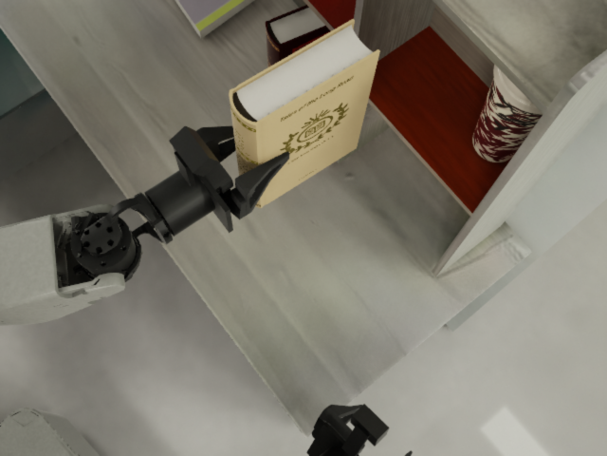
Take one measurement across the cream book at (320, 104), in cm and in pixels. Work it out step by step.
Real size ≈ 17.1 cm
Edges: (236, 154), (374, 73)
Size in pixels = √((374 - 236)² + (154 - 73)²) = 160 px
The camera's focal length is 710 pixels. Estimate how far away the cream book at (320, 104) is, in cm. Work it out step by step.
Depth = focal length · real size / size in pixels = 710 · 17.1 / 160 = 75.9 cm
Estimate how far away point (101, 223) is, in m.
0.721
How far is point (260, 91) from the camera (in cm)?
69.7
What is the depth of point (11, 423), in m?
1.505
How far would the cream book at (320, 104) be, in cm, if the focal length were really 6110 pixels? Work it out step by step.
Depth = focal length · real size / size in pixels = 6110 · 17.1 / 160 = 653.0 cm
